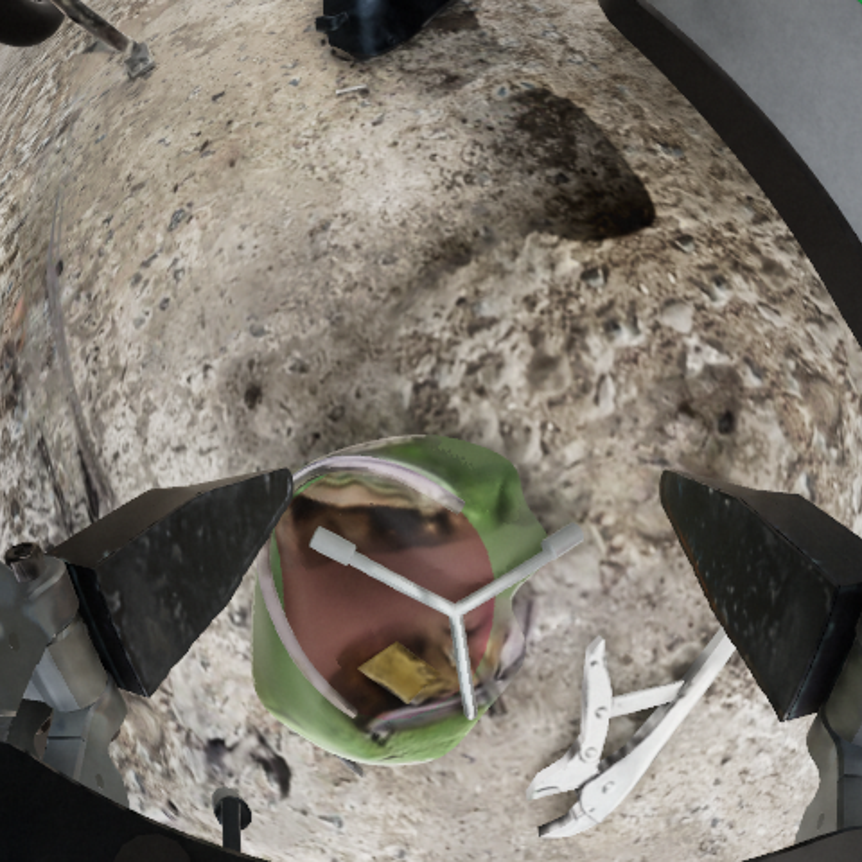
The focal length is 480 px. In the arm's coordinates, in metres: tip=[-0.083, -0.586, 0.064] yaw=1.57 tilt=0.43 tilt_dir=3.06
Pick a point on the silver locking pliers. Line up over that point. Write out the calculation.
Silver locking pliers: pixel (561, 776)
Going straight down, the gripper lands at: (480, 499)
Error right in the image: about 0.046 m
Error up in the image: about -0.169 m
Image right, in the arm's axes = (cos(yaw), sin(yaw)) = (cos(1.57), sin(1.57)) = (0.001, 1.000)
Image up, in the arm's axes = (-sin(yaw), cos(yaw)) = (-1.000, 0.001)
Move = error right * image right + error up * image up = 0.046 * (0.001, 1.000) + (-0.169) * (-1.000, 0.001) = (0.169, 0.046) m
Goal = tip + move = (-0.083, -0.586) + (0.169, 0.046) = (0.086, -0.540) m
Distance to move = sqrt(0.169^2 + 0.046^2) = 0.175 m
Lined up before the move (within 0.02 m)? 0.175 >= 0.02, so no
